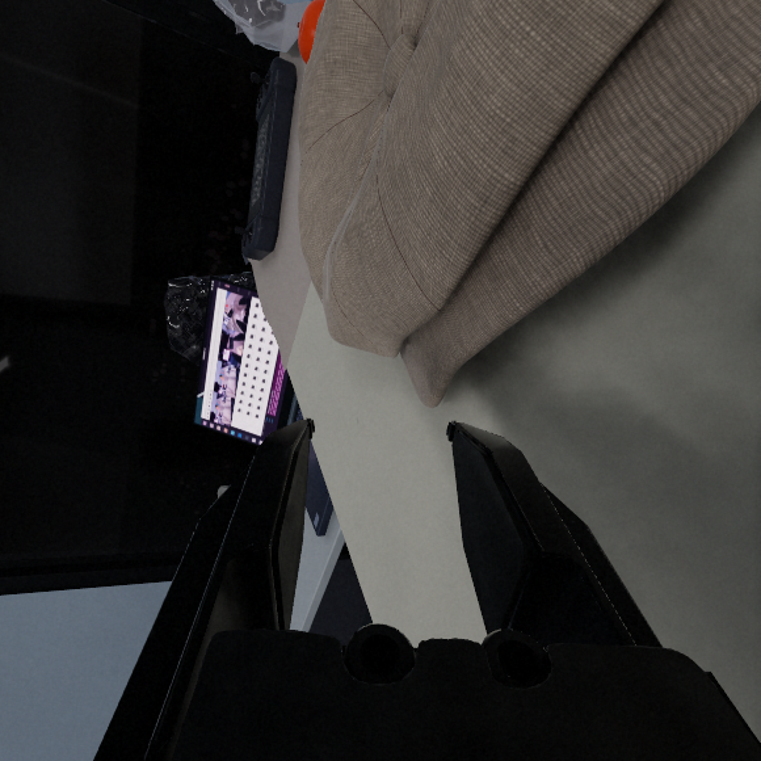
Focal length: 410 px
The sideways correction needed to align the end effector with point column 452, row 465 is 36 mm to the right.
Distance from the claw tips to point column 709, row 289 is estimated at 86 mm.
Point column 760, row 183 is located 101 mm from the end effector's fingertips.
